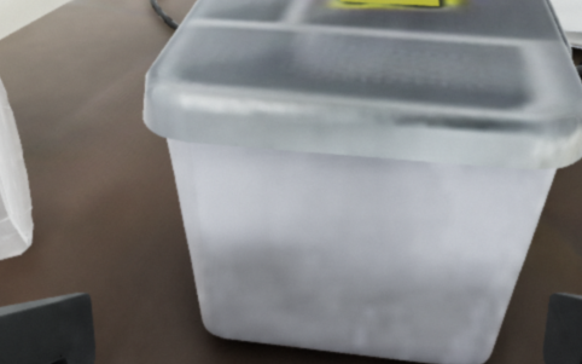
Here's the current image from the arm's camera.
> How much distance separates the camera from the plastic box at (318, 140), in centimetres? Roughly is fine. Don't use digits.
twelve centimetres
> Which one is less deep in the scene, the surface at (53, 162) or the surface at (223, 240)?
the surface at (223, 240)
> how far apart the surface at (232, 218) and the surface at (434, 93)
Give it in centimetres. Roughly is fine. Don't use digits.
five centimetres
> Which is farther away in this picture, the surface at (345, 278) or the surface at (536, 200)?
the surface at (345, 278)
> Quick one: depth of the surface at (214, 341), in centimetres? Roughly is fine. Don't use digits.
eighteen centimetres
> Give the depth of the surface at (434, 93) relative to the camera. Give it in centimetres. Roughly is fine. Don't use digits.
twelve centimetres
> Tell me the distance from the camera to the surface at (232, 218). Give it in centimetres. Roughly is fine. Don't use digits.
fourteen centimetres
